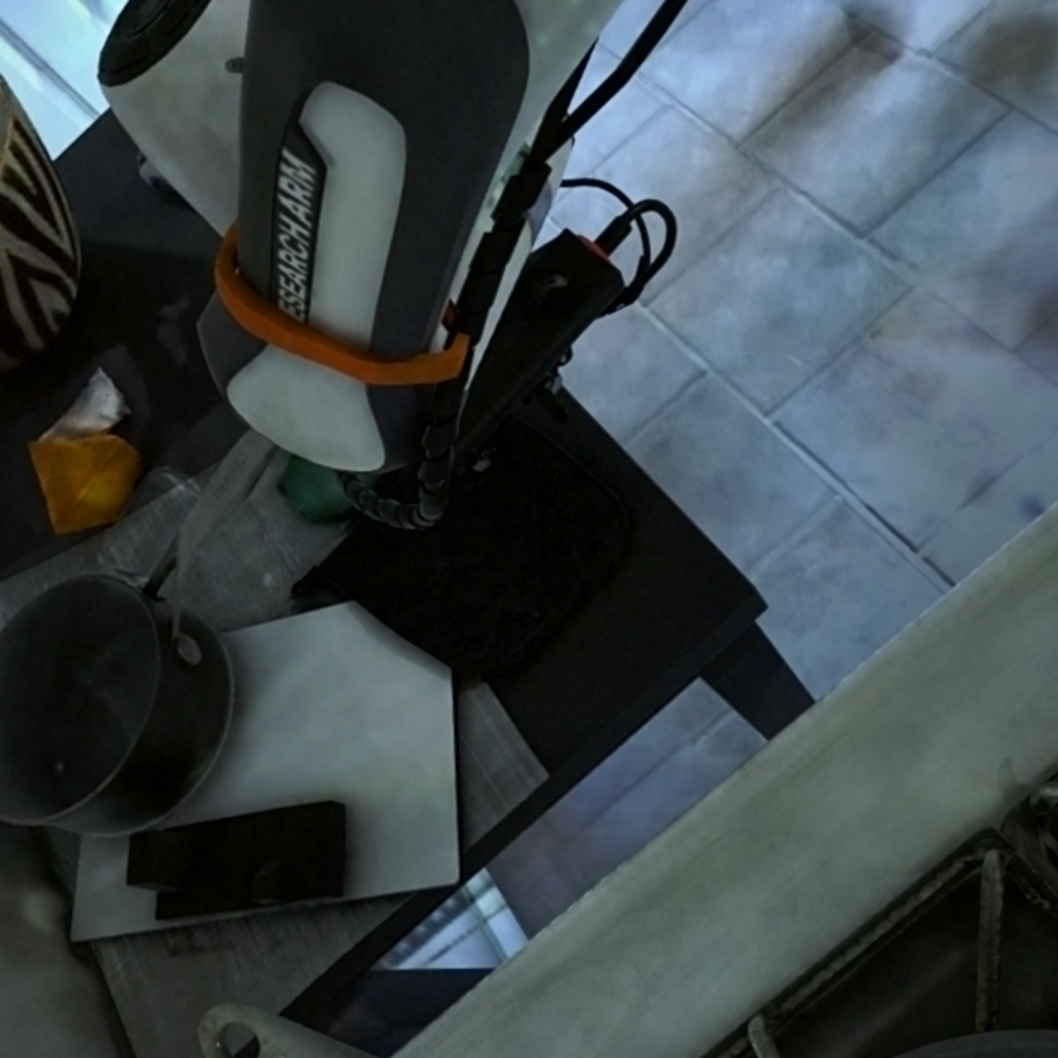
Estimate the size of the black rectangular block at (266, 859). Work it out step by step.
Real size ≈ 13.6 cm
Endpoints: (126, 882), (346, 846)
Size in the image = √((346 − 126)² + (882 − 846)²) = 223 px
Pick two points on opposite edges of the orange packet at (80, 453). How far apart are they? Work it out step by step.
Real size ≈ 7.5 cm
Endpoints: (36, 468), (121, 440)
Size in the image = √((121 − 36)² + (468 − 440)²) = 89 px
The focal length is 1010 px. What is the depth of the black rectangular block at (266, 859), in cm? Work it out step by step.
Distance = focal length × real size / size in the image = 1010 × 13.6 / 223 = 61.6 cm
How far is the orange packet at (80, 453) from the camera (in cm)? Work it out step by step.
Distance = focal length × real size / size in the image = 1010 × 7.5 / 89 = 85.1 cm
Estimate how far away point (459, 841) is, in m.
0.615
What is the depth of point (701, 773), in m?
1.341
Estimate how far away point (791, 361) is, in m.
1.516
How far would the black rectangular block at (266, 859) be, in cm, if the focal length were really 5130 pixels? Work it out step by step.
Distance = focal length × real size / size in the image = 5130 × 13.6 / 223 = 312.9 cm
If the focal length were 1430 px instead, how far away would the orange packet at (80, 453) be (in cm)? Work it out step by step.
Distance = focal length × real size / size in the image = 1430 × 7.5 / 89 = 120.5 cm
